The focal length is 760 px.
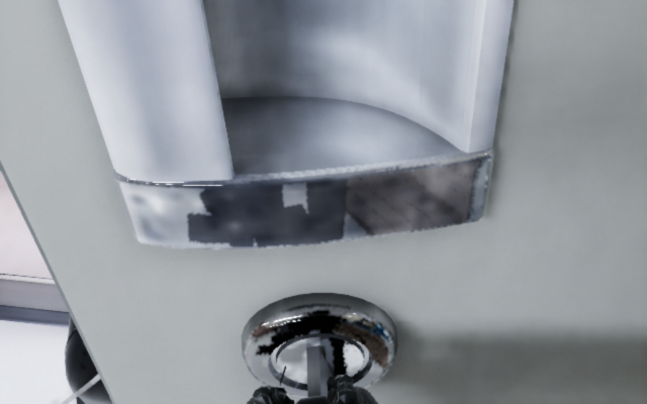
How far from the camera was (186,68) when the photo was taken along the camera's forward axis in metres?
0.071

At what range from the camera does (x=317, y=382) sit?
0.102 meters

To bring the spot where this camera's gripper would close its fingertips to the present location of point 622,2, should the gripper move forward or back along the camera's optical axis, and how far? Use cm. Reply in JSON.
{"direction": "back", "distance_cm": 2.3}

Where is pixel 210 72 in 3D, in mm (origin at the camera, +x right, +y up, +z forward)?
(-11, 12, 72)

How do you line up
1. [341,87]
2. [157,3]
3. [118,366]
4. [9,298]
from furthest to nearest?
[9,298]
[118,366]
[341,87]
[157,3]

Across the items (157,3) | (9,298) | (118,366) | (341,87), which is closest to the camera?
(157,3)

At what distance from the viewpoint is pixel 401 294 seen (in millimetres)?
103

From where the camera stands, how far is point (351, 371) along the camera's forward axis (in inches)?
4.32

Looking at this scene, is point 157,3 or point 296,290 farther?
point 296,290

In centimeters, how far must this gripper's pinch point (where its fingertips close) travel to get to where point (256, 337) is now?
1.5

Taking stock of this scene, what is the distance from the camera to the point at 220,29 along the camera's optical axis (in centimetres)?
8.5

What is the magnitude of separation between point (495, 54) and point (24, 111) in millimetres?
49

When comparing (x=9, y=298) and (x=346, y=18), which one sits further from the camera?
(x=9, y=298)

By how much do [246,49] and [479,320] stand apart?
5.1cm

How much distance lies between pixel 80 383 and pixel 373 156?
1.128 meters

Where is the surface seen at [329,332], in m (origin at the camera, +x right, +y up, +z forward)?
(0.001, -0.018, 0.102)

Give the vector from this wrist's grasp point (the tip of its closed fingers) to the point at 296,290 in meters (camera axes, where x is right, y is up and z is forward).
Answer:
(-0.002, 0.016, 0.007)

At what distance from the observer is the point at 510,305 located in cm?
10.6

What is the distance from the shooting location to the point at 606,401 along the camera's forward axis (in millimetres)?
125

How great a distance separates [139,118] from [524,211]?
0.154ft

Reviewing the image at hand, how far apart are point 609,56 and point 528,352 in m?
0.053

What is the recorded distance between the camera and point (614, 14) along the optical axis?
0.073m

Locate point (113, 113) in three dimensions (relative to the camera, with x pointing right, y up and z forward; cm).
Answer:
(-2.1, 0.9, 7.6)

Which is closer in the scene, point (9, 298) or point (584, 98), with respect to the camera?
point (584, 98)

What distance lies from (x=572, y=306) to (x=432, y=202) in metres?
0.033

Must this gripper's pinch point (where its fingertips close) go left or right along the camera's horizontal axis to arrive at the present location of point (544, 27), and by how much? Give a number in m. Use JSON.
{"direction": "right", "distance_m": 0.023}

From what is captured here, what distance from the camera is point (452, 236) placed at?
0.312 ft
